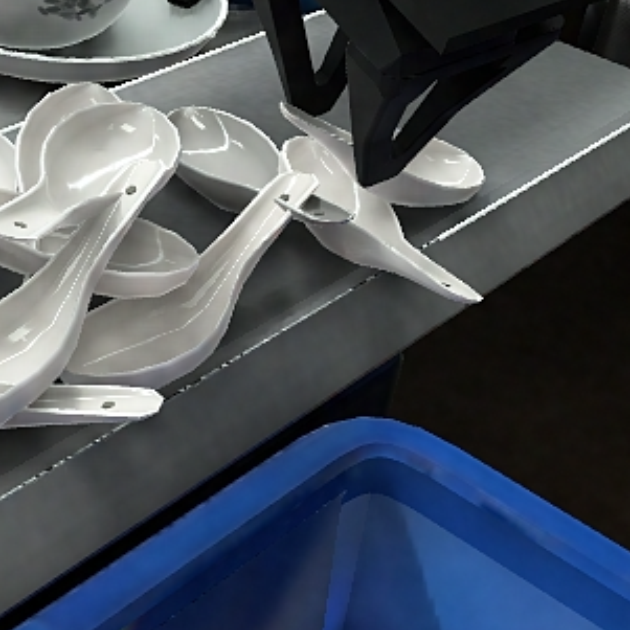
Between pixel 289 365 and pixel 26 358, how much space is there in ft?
0.27

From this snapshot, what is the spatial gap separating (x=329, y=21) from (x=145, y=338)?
0.969ft

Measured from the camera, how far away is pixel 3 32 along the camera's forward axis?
708 millimetres

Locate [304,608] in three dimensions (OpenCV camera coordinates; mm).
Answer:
(-3, 88, 507)

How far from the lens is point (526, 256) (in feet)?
1.98

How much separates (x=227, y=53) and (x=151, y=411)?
31.1 cm

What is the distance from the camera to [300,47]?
0.51 meters

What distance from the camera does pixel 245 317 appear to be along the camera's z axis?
0.53m

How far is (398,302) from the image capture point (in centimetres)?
54.9

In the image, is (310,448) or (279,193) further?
(279,193)

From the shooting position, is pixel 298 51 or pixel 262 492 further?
pixel 298 51

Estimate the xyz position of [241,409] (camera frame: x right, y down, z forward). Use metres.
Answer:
(-0.021, 0.027, 0.489)

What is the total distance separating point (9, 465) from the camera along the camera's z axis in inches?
17.68

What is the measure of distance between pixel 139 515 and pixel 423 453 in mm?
95

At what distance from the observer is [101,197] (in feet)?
1.62

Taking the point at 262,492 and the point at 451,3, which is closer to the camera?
the point at 451,3

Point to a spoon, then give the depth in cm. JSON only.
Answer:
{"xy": [59, 407], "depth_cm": 44.3}

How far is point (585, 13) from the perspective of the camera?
909mm
